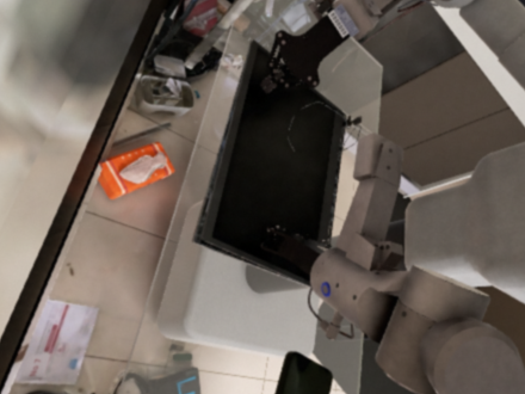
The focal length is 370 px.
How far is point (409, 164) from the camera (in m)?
2.122
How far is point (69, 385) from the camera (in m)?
1.042
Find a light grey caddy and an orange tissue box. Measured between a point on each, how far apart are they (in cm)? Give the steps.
Light grey caddy: at (146, 87), depth ≈ 134.8 cm
Orange tissue box: at (111, 178), depth ≈ 116.6 cm
Gap in the image plane ≈ 34.4 cm
Depth gap = 134.8 - 116.6 = 18.2 cm
Straight-line distance = √(gap in the image plane² + depth gap²) = √(34.4² + 18.2²) = 38.9 cm
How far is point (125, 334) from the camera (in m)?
1.166
